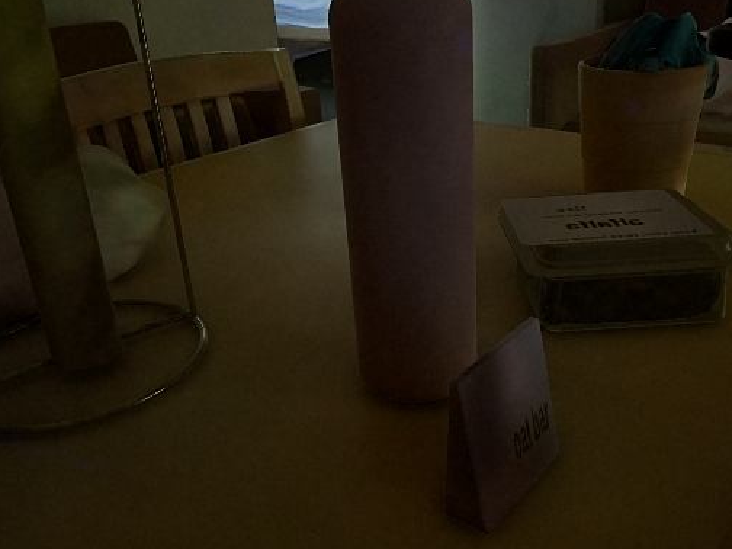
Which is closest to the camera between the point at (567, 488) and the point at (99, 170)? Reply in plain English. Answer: The point at (567, 488) is nearer the lens.
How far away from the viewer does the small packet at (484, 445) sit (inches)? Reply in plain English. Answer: About 12.2 inches from the camera.
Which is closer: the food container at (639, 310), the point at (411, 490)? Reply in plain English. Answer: That would be the point at (411, 490).
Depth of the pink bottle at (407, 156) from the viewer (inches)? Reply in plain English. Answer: 13.7 inches or so.
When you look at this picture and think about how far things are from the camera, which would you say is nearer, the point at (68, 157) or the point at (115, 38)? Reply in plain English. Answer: The point at (68, 157), I think.
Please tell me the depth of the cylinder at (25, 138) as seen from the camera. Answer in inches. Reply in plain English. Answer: I'd estimate 15.6 inches.
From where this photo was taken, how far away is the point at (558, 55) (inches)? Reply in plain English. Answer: That's 88.1 inches.
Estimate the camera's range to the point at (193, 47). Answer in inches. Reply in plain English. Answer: The depth is 92.9 inches.
